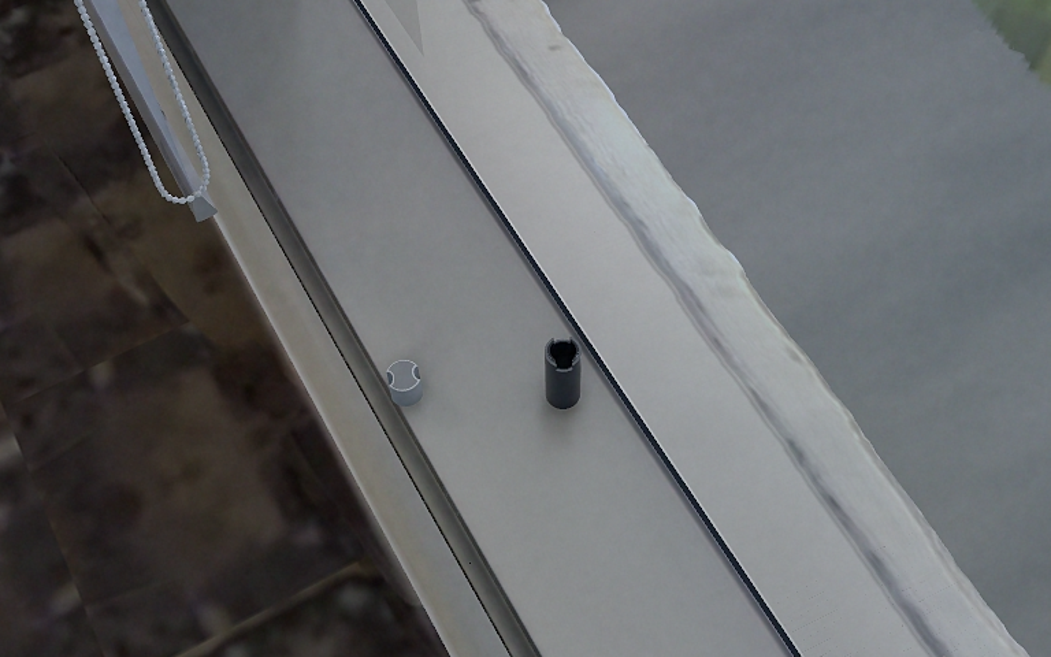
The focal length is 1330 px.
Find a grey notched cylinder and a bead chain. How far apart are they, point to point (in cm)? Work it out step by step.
Grey notched cylinder: at (405, 374), depth ≈ 88.3 cm
Bead chain: at (164, 63), depth ≈ 81.8 cm
Difference in the image plane ≈ 24.0 cm
Depth difference = 88.3 − 81.8 = 6.5 cm
Straight-line distance = √(difference in the image plane² + depth difference²) = √(24.0² + 6.5²) = 24.9 cm
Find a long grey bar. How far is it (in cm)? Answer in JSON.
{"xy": [123, 47], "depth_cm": 93.0}
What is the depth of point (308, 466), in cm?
202.5
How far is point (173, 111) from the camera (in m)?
1.981
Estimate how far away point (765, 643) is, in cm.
81.2
